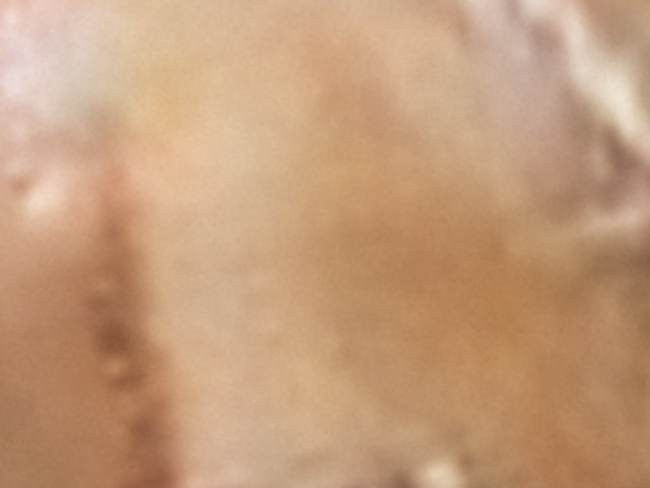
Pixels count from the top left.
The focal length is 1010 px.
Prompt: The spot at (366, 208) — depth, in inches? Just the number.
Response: 3.9

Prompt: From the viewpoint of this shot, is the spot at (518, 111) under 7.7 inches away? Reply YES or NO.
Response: YES

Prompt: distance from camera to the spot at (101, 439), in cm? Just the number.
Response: 10.6

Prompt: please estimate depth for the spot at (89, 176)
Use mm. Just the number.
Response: 99

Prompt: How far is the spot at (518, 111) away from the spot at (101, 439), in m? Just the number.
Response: 0.055

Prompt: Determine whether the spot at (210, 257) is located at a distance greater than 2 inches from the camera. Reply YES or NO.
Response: YES

